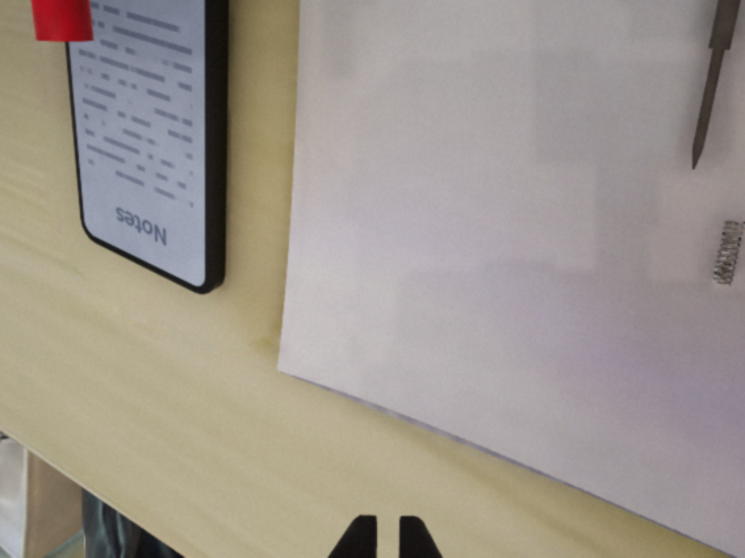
Which way, up or down in its own camera frame, should the end effector shift to point directly at point (333, 126)? Answer: Up.
I want to touch the red pen located at (63, 16). How should I move, in my own frame? Answer: Left: 4.5 centimetres, up: 7.6 centimetres, forward: 1.6 centimetres.
what correction lines the end effector up with point (365, 43)? horizontal and vertical Answer: Left: 1.0 centimetres, up: 6.5 centimetres.
Distance the end effector must still advance to come level with point (365, 43)? Answer: 12.1 centimetres.
How far left or right of the fingertips is point (333, 126)? Answer: Left: 2.0 centimetres.
